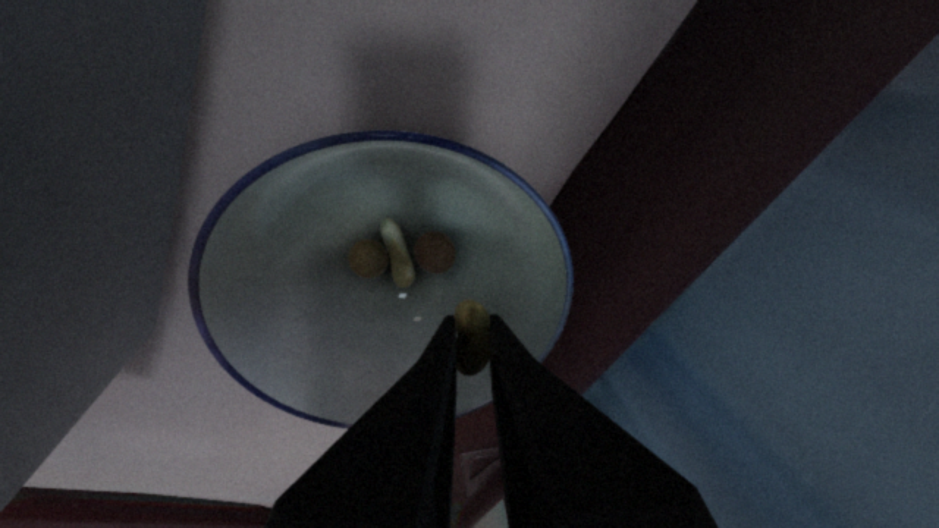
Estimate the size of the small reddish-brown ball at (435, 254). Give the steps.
Real size ≈ 2.2 cm
Edge pixels: (435, 231), (435, 274)
Apparent size = 274 − 231 = 43 px
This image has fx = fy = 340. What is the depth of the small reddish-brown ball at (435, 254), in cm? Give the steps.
Depth = focal length × real size / apparent size = 340 × 2.2 / 43 = 17.4 cm
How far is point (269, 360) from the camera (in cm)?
14.3
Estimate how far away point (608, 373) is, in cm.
30.0
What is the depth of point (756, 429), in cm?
20.1
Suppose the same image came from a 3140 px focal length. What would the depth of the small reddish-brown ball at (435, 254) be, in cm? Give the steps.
Depth = focal length × real size / apparent size = 3140 × 2.2 / 43 = 160.7 cm
